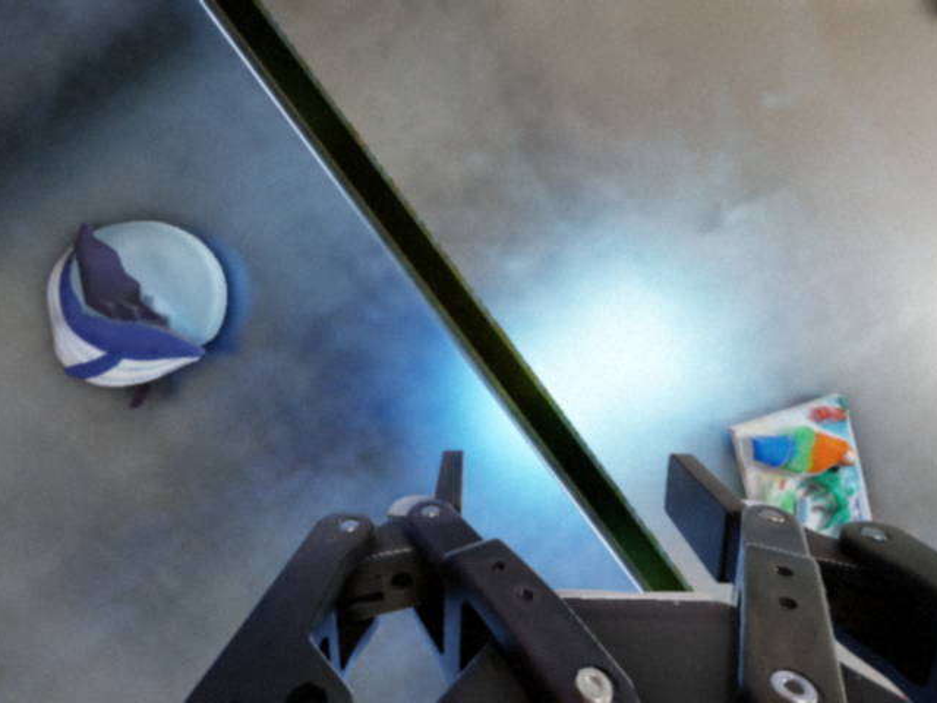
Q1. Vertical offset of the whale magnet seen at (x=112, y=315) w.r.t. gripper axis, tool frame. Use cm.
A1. up: 5.1

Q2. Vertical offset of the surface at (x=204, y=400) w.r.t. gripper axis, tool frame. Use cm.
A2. up: 1.4

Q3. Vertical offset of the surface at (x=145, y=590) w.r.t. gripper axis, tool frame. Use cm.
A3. down: 6.8

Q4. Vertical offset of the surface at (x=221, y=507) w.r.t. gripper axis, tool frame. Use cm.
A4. down: 3.1

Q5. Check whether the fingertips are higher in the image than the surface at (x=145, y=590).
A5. yes

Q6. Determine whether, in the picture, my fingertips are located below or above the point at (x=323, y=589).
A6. above

